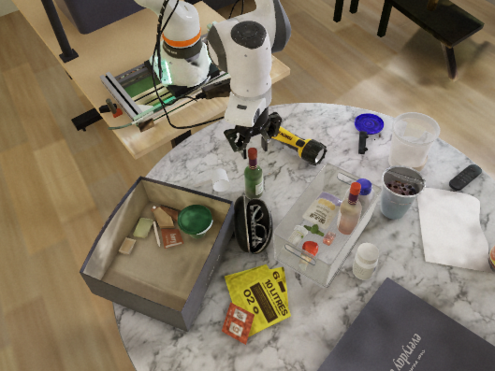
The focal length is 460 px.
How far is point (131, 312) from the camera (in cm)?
111.1
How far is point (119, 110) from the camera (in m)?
1.470
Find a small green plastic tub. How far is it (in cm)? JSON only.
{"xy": [195, 215], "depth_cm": 118.8}
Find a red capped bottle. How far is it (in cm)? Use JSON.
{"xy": [347, 225], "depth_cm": 113.5}
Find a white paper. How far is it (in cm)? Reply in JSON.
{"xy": [447, 215], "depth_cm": 117.7}
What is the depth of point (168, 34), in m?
1.324
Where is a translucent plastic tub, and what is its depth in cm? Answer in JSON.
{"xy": [416, 125], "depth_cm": 125.4}
